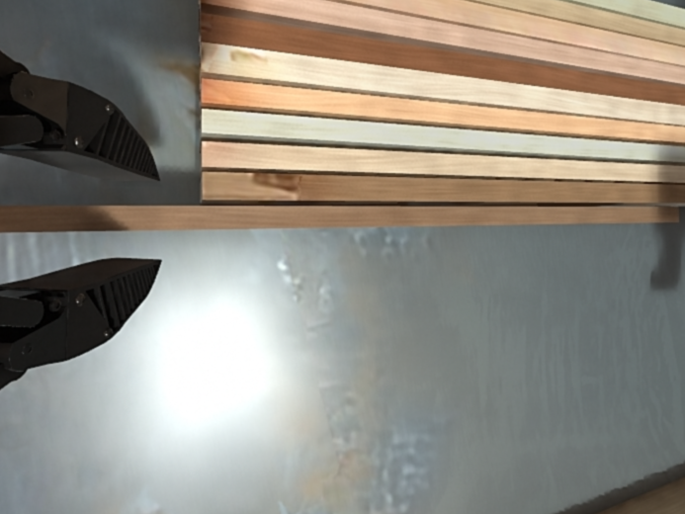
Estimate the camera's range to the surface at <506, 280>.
34.2 cm.
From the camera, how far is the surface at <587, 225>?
37.4 cm.
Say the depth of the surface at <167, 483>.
24.6 cm.
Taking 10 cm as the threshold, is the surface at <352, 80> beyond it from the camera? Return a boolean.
True
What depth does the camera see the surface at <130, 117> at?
21.0 cm.
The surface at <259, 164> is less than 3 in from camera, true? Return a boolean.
False
